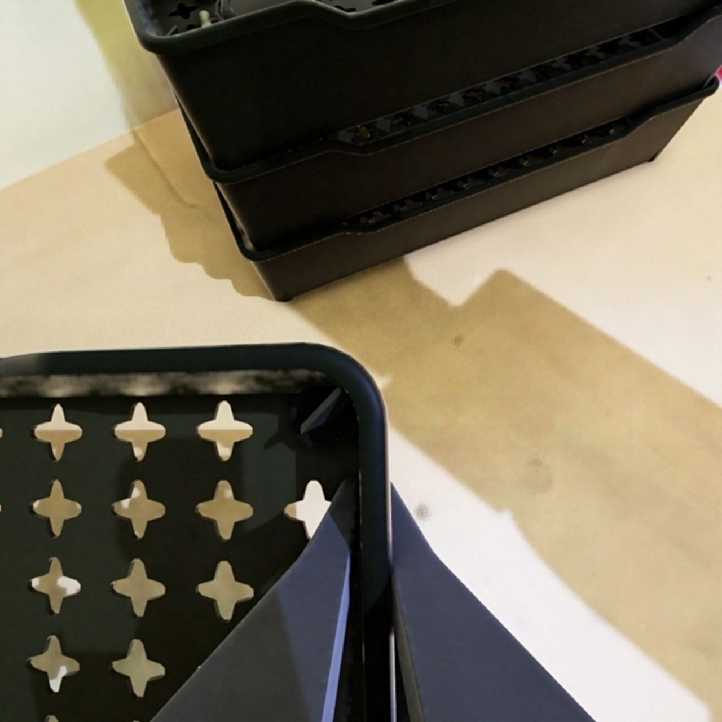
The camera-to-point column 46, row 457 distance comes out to 130 mm.
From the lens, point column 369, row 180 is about 236 mm away.
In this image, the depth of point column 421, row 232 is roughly 293 mm.
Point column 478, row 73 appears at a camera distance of 209 mm.
